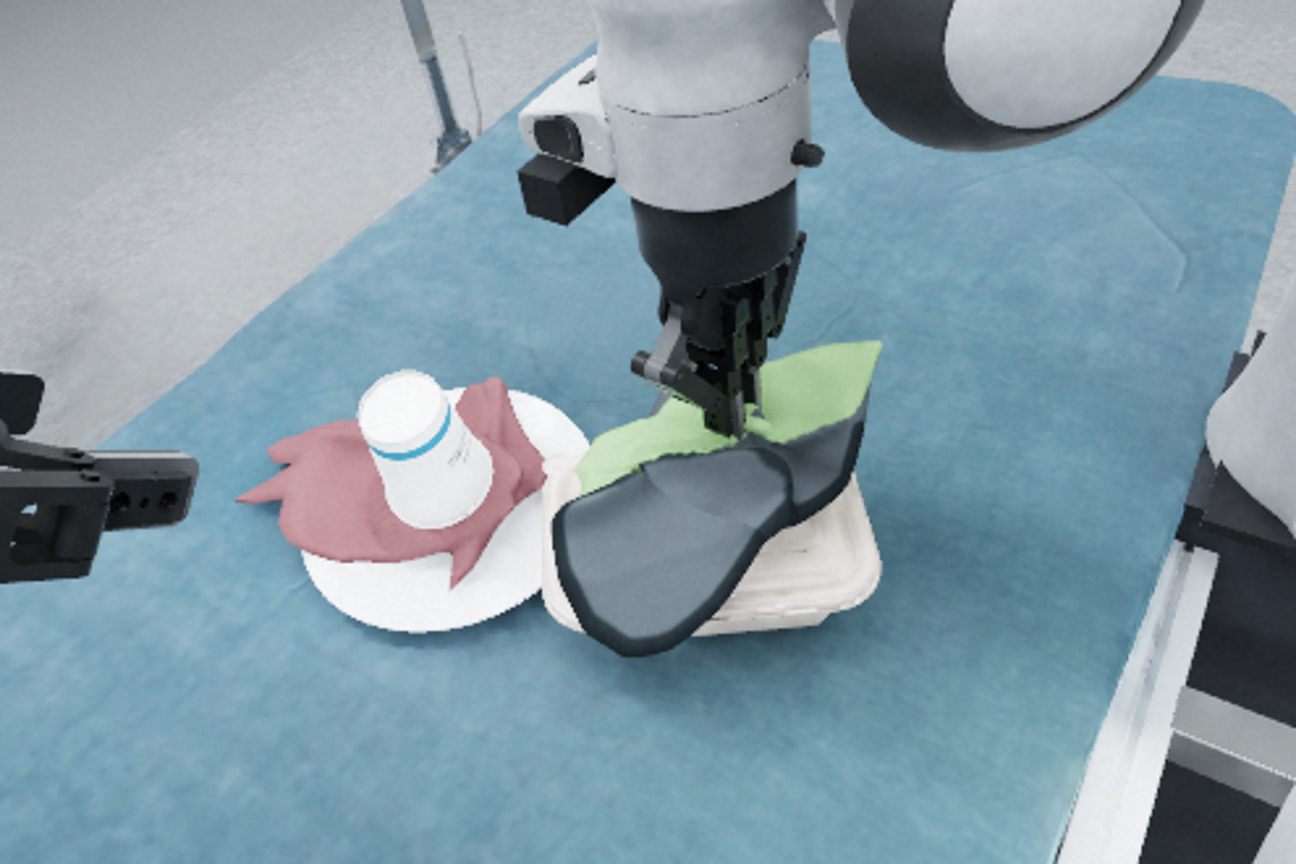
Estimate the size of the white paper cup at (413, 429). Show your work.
True size ≈ 10.3 cm
Opposite edges: (387, 376), (460, 520)
Apparent size = √((460 − 387)² + (520 − 376)²) = 161 px
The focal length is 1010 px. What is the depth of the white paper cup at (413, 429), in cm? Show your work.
Depth = focal length × true size ÷ apparent size = 1010 × 10.3 ÷ 161 = 64.6 cm
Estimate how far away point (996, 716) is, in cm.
51.0
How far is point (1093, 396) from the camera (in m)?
0.649
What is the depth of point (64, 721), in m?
0.618
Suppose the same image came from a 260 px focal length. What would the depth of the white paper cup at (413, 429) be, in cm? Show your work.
Depth = focal length × true size ÷ apparent size = 260 × 10.3 ÷ 161 = 16.6 cm
